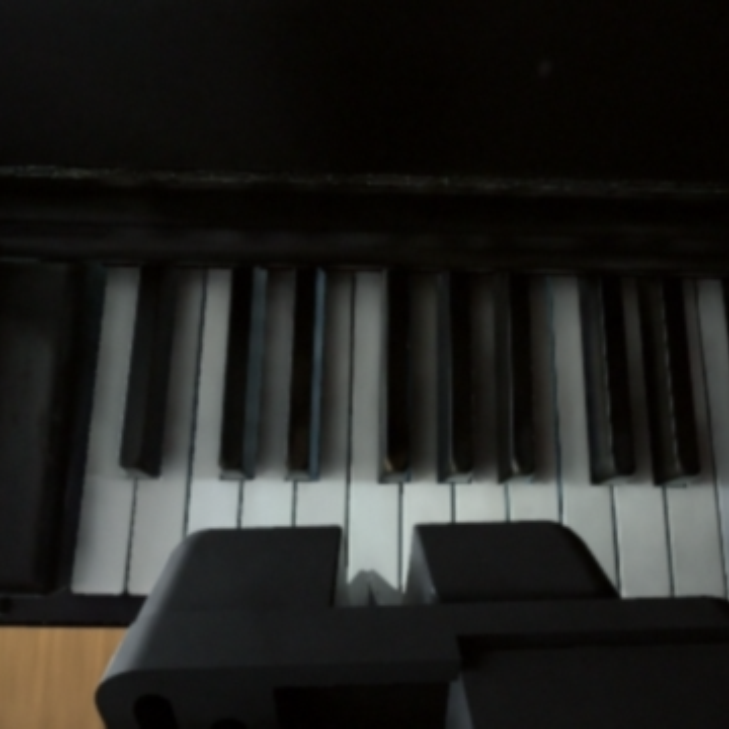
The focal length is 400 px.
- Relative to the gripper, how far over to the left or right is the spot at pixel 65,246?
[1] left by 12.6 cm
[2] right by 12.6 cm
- 1
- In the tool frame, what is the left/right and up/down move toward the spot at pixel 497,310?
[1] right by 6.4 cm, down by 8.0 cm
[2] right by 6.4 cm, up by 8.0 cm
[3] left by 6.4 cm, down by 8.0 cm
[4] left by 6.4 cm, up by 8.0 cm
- 2
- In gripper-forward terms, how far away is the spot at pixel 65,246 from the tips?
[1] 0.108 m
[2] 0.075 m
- 2
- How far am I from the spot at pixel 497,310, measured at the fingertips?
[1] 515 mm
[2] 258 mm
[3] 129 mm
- 3
